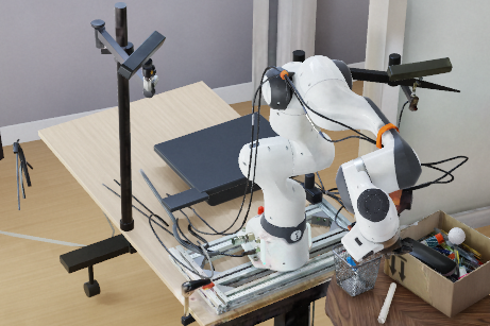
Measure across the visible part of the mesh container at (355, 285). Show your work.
True span ≈ 10.4 cm
Opposite edges: (335, 267), (376, 278)
Span in pixels = sqrt((376 - 335)^2 + (278 - 267)^2) = 42 px
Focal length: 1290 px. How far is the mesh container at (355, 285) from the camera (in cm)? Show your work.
Depth = focal length * true span / span in pixels = 1290 * 10.4 / 42 = 319.4 cm
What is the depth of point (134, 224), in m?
3.741
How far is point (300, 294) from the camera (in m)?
3.548
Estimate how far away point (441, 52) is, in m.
4.507
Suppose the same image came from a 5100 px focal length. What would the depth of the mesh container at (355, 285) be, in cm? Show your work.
Depth = focal length * true span / span in pixels = 5100 * 10.4 / 42 = 1262.9 cm
